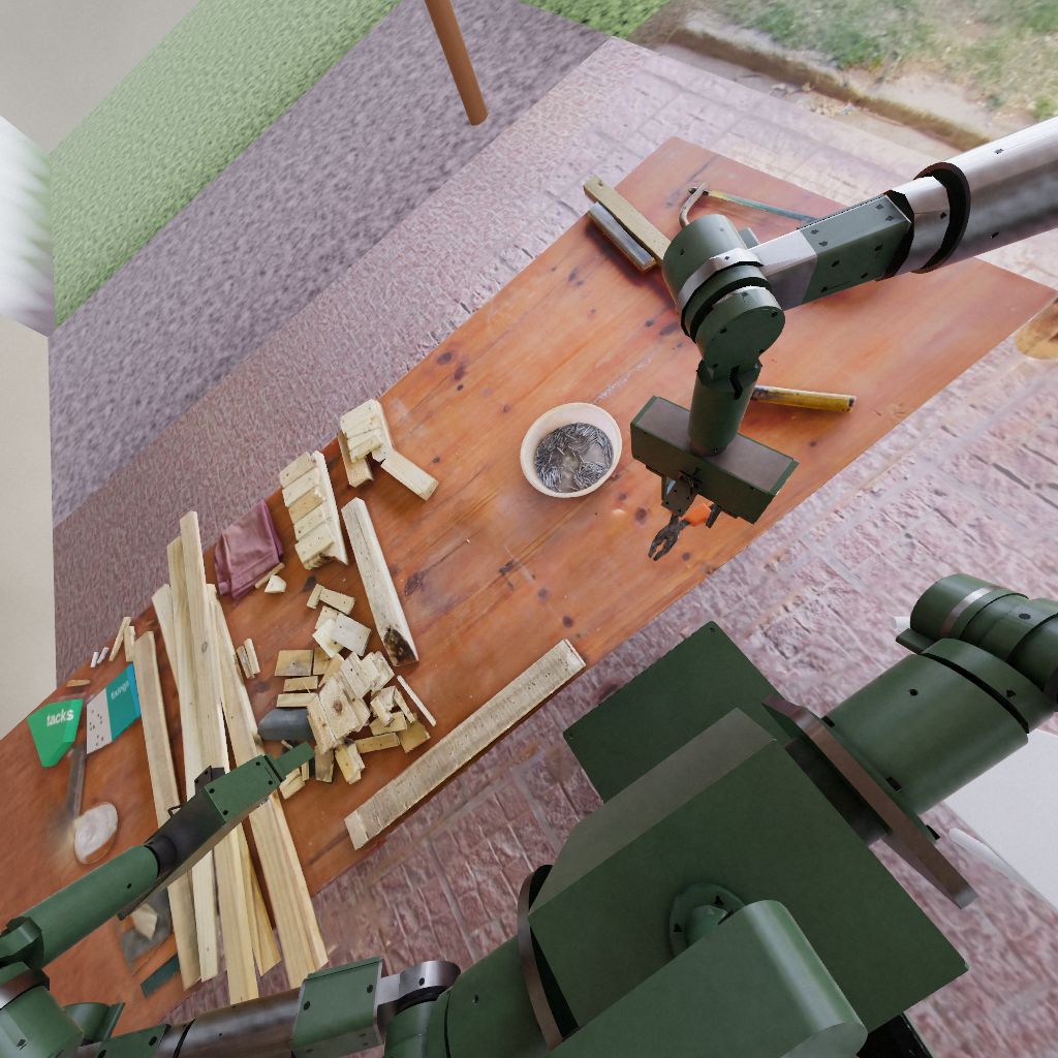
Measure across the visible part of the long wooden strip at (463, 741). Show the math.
True size ~ 46.4 cm
Edge pixels: (350, 834), (576, 651)
Size in pixels = sqrt((576 - 350)**2 + (834 - 651)**2) = 291 px
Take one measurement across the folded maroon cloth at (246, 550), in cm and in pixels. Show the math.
True size ~ 17.6 cm
Edge pixels: (217, 576), (275, 527)
Size in pixels = sqrt((275 - 217)**2 + (576 - 527)**2) = 76 px
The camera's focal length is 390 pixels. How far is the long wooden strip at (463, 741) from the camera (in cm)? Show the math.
Depth = focal length * true size / size in pixels = 390 * 46.4 / 291 = 62.2 cm
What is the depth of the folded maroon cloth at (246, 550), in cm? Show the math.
Depth = focal length * true size / size in pixels = 390 * 17.6 / 76 = 90.3 cm
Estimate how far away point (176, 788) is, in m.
0.770
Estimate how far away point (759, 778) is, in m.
0.324
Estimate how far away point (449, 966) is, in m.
0.472
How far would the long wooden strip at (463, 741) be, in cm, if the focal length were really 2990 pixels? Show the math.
Depth = focal length * true size / size in pixels = 2990 * 46.4 / 291 = 476.8 cm
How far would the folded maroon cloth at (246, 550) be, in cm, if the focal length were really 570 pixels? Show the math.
Depth = focal length * true size / size in pixels = 570 * 17.6 / 76 = 132.0 cm
